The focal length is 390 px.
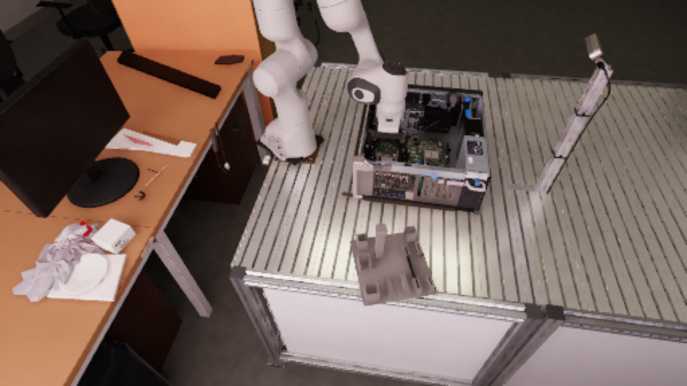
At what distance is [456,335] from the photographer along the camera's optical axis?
4.157ft

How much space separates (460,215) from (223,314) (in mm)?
1288

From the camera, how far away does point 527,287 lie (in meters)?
1.09

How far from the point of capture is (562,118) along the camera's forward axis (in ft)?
5.21

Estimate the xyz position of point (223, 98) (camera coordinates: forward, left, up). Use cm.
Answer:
(187.5, 57.9, 45.6)

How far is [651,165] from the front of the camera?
4.567 feet

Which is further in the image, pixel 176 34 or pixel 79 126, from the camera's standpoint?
pixel 176 34

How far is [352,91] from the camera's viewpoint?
1164mm

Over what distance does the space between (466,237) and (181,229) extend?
1701 mm

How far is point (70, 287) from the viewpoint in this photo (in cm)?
119.3

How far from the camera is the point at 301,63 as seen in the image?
120.4 centimetres

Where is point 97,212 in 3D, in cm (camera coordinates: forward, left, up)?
(141.8, 89.8, -7.1)

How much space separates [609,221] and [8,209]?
210.0 centimetres

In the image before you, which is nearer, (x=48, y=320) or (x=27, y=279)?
(x=48, y=320)

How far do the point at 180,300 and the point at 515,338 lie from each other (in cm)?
157.6

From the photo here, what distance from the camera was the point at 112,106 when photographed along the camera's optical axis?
4.908 ft

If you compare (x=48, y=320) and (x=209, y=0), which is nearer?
(x=48, y=320)
